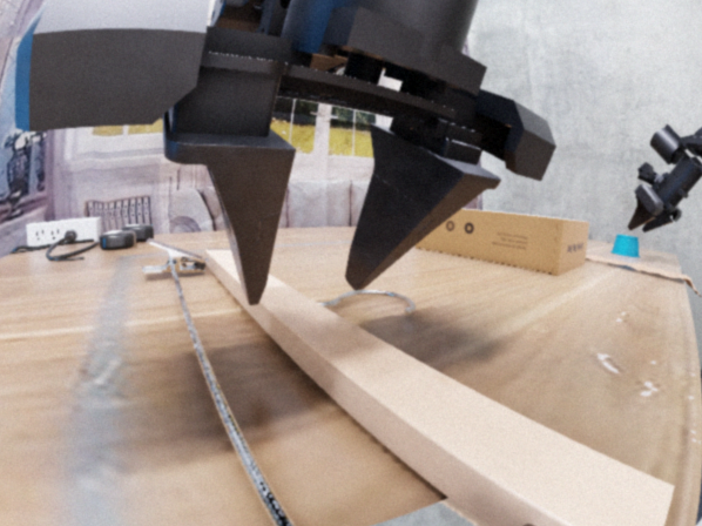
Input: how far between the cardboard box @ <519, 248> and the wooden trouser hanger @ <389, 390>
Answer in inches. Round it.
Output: 13 inches
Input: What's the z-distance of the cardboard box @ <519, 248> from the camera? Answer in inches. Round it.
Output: 14 inches
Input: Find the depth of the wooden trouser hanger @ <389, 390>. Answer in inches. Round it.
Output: 3 inches
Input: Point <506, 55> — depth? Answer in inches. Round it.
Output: 44 inches
